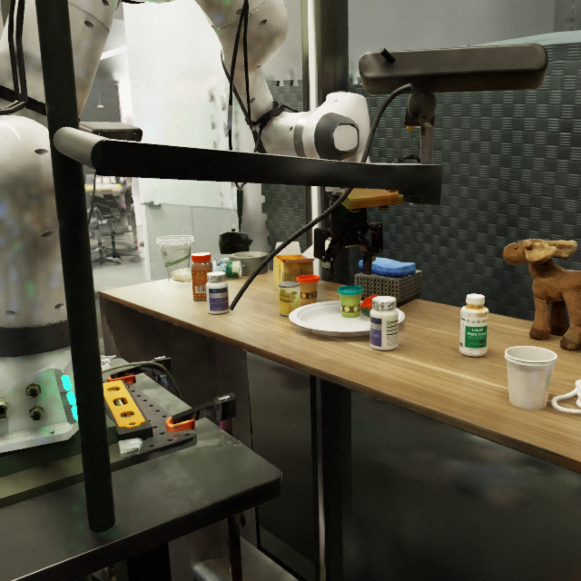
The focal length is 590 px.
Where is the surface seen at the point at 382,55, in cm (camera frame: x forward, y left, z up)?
(56.1, -8.7, 22.1)

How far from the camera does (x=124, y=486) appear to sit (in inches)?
27.85

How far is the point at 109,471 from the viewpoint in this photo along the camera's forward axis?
1.986 ft

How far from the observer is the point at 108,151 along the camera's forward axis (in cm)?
40.1

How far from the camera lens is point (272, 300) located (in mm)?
1341

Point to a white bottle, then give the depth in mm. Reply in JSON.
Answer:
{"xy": [477, 339], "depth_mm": 918}

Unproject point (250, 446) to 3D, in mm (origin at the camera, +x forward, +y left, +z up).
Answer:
(1897, 129, -497)

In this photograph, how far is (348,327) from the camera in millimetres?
1106

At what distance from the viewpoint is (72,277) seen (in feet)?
1.808

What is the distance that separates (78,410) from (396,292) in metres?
0.787

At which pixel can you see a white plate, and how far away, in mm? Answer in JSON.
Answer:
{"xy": [317, 317], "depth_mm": 1182}

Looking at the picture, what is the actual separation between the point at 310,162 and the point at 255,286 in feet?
3.276

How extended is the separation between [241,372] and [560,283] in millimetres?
1060

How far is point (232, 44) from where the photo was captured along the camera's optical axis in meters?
0.881

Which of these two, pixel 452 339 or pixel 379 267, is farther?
pixel 379 267

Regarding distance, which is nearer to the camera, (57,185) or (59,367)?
(57,185)

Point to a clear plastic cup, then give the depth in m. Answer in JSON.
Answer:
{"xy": [173, 258], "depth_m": 1.507}

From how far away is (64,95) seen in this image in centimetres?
52.1

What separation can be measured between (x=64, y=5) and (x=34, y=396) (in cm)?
44.8

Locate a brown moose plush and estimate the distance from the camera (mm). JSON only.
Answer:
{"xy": [546, 280], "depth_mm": 984}

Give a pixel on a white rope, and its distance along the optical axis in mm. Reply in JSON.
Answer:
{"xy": [569, 394], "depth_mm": 768}

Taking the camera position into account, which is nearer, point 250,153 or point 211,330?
point 250,153
